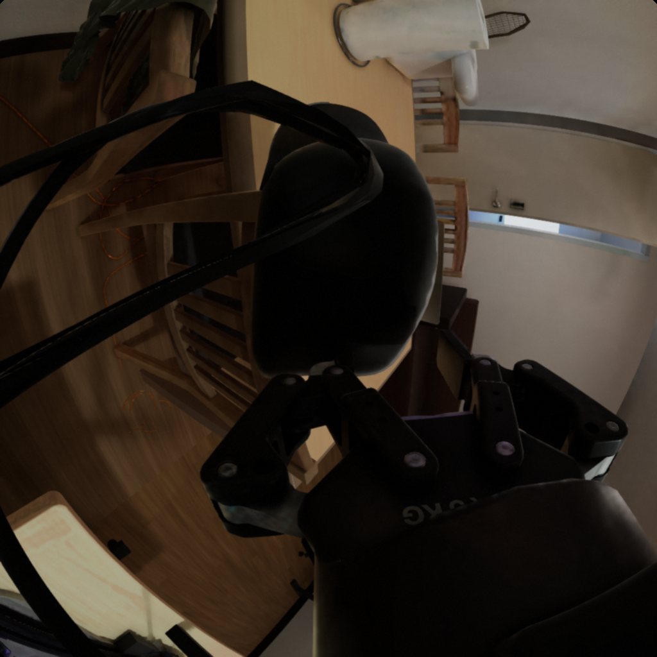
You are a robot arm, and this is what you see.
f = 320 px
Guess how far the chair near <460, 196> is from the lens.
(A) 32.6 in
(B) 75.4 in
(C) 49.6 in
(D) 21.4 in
(C)
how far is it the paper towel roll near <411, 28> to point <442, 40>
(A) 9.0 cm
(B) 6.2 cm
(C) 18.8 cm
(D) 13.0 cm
(B)
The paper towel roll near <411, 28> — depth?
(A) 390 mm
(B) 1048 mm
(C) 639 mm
(A)
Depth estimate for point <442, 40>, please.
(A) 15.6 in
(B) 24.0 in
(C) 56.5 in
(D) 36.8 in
(A)
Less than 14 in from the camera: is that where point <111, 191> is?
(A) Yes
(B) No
(B)
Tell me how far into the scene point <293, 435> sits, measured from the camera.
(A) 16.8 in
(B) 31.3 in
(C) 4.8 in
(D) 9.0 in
(C)
